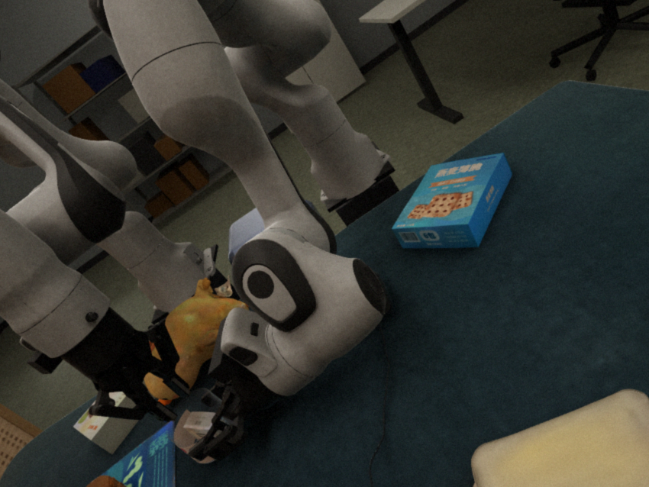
Looking at this photo, what's the depth of the blue cookie box at (476, 186)? 665 millimeters
Roughly how far is the blue cookie box at (476, 186) from the spot at (263, 239) in the actual scene? 343 millimeters
How much distance lies between the spot at (602, 460) and the spot at (308, 275), point to point? 302 millimeters
